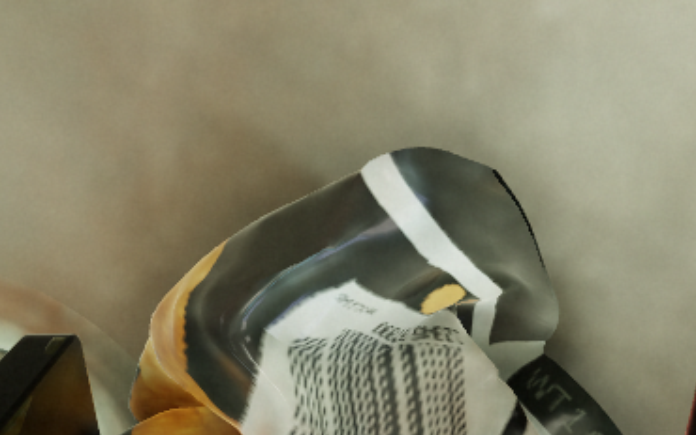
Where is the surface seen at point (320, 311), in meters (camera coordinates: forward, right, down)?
(0.064, -0.003, 0.010)

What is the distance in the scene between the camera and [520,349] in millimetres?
100

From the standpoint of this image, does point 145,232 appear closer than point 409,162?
No

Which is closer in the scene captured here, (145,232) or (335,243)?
(335,243)

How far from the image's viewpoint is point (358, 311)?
0.067 m

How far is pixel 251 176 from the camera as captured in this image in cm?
10.1

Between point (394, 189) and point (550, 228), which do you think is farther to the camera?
point (550, 228)

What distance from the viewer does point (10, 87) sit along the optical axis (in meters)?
0.098

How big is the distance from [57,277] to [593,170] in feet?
0.311

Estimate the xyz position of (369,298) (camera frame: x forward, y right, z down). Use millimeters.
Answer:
(66, 2, 9)

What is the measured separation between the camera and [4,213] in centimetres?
10.8

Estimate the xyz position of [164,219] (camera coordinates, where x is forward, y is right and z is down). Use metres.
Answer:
(0.106, -0.031, 0.000)

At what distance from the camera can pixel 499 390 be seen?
0.268 ft

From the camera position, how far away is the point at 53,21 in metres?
0.094

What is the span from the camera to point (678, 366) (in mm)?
109

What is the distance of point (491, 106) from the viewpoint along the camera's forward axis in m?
0.093

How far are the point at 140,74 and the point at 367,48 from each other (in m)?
0.035

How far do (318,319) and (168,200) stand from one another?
0.050 meters

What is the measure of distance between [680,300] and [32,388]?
10.0 centimetres

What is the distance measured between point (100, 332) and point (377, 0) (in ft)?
0.257
